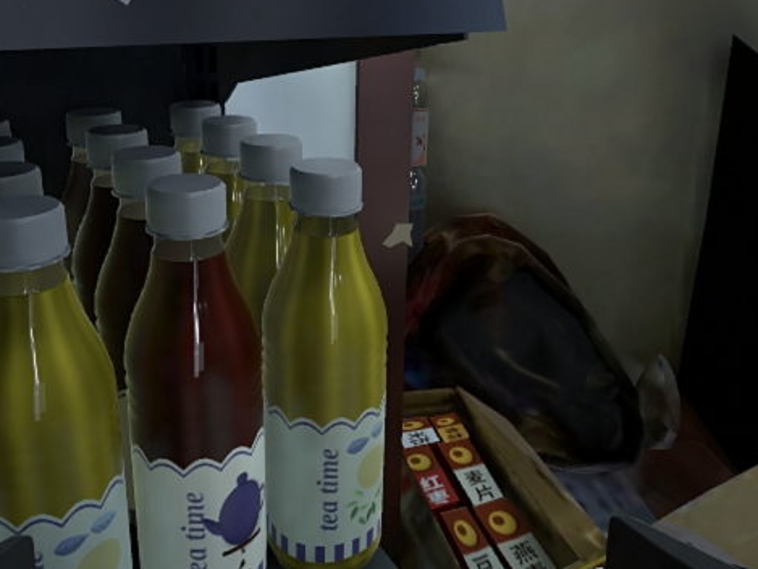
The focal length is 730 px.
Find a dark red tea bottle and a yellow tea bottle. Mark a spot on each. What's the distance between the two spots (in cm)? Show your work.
Dark red tea bottle: pixel (188, 501), depth ≈ 31.1 cm
Yellow tea bottle: pixel (309, 464), depth ≈ 34.2 cm
Gap across the image ≈ 5.1 cm
Depth gap = 34.2 - 31.1 = 3.1 cm
Total distance = sqrt(gap across the image^2 + depth gap^2) = sqrt(5.1^2 + 3.1^2) = 6.0 cm
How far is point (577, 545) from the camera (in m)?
0.744
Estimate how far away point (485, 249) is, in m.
1.312
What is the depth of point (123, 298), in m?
0.346
